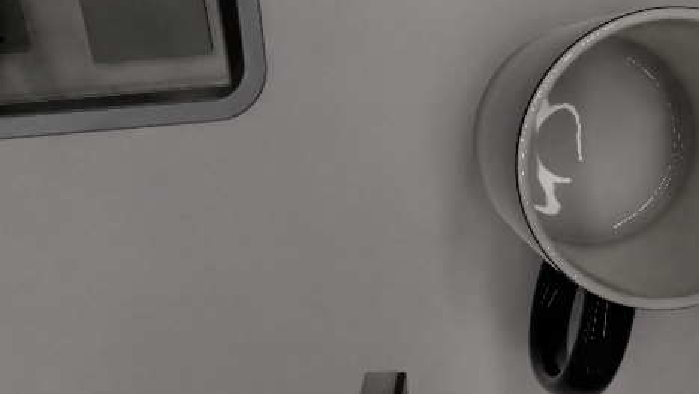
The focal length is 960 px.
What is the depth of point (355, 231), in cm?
34.9
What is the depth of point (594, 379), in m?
0.280
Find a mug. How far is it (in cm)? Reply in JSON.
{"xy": [683, 162], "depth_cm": 34.7}
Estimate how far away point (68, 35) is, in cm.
37.6
